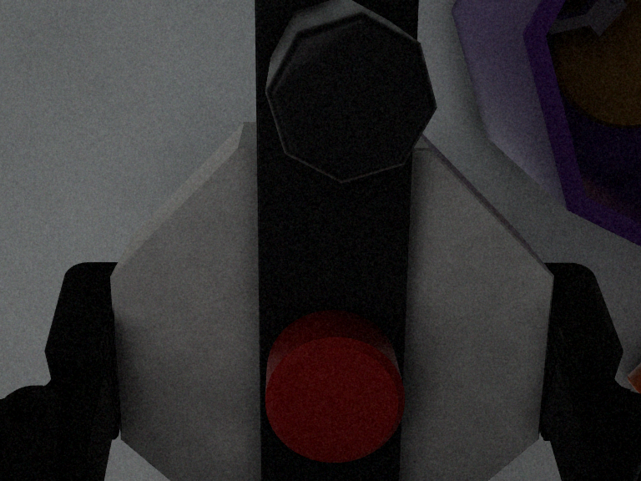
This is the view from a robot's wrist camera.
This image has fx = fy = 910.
Q1. Tell me how far it is between the surface at 319,371 and the surface at 196,61. (in millimeters) Digits only.
A1. 147

Q2. From the camera, how far is the surface at 196,61? (in millimeters) Digits only.
A2. 243

Q3. Of the two, the surface at 519,219 and the surface at 519,369, which is closest to the camera?
A3. surface at 519,369

Q4. Could you check if the surface at 27,62 is closer to the camera than 560 mm?
A4. yes

Q5. For this image, determine the depth of the surface at 520,251. (in millimeters) Digits only.
A5. 124

Q6. Report the point-to-point distance between the surface at 519,219 and the surface at 273,147. (in millimeters) Digits only.
A6. 157

Q7. From the camera, how far is the surface at 273,147? (in millimeters) Digits only.
A7. 116

Q8. How far back from the lens is the surface at 319,371? (in millimeters) Digits only.
A8. 115

